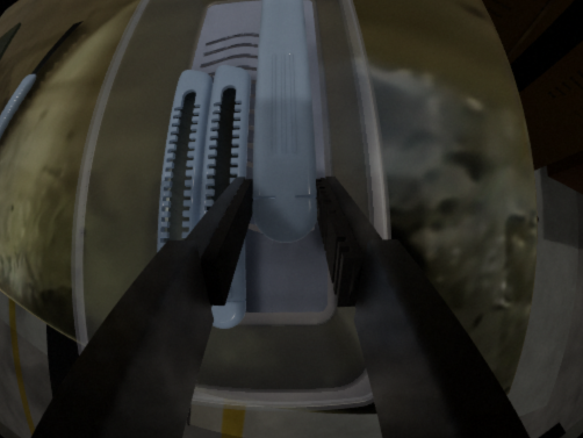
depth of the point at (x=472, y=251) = 14.3 centimeters
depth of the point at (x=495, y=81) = 16.4 centimeters
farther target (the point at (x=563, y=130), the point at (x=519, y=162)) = The point at (x=563, y=130)
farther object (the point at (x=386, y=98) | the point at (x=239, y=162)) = The point at (x=386, y=98)
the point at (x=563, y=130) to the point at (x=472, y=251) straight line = 109.1 centimeters
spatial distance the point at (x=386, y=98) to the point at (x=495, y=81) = 12.8 centimeters
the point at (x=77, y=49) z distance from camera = 17.0 centimeters
